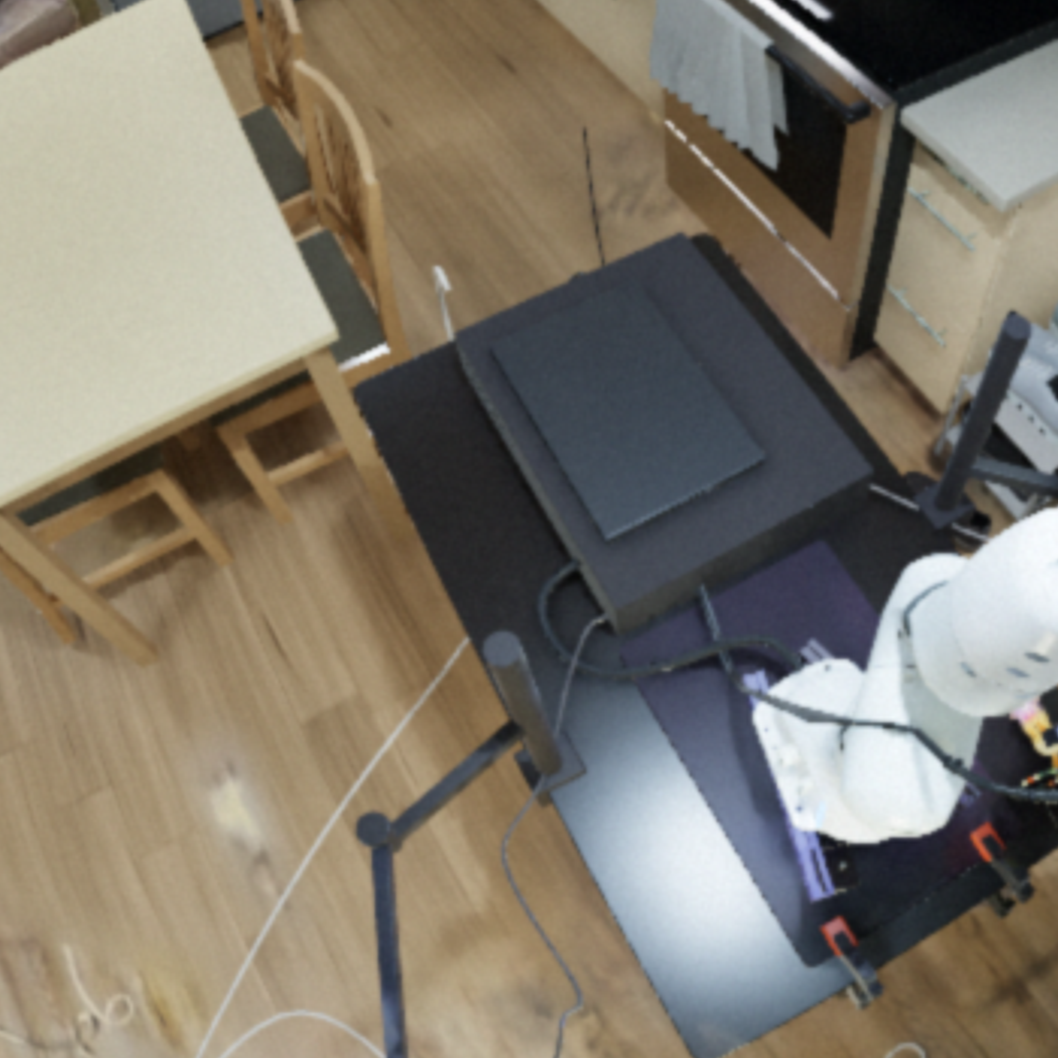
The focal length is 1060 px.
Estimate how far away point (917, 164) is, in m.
1.969
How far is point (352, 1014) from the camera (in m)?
1.776
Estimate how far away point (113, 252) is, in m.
1.884
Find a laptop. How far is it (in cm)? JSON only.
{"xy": [624, 358], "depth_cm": 141.0}
